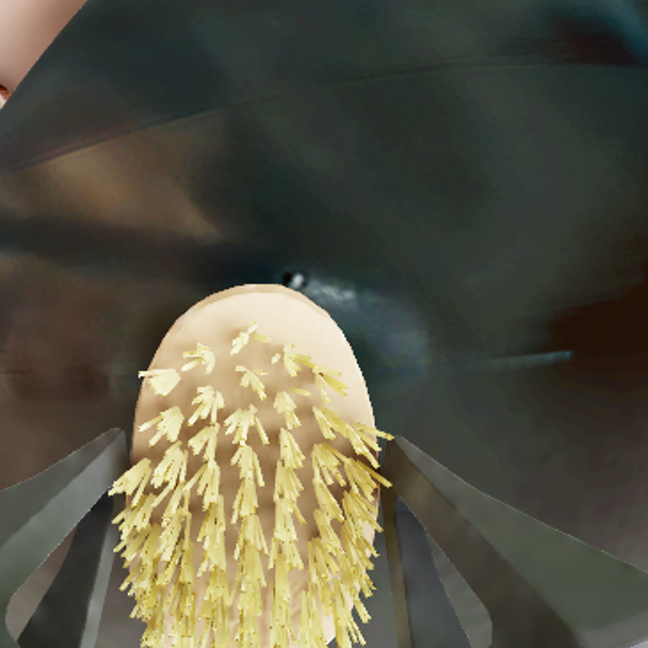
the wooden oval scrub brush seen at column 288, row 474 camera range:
107mm.
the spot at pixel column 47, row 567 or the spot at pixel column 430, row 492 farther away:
The spot at pixel column 47, row 567.
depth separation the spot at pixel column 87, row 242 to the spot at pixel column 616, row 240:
22mm.
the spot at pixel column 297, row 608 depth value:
122mm.
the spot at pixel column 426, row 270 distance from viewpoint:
155mm.
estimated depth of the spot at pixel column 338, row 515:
100mm.
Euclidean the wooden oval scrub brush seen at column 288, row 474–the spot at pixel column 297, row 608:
48mm.
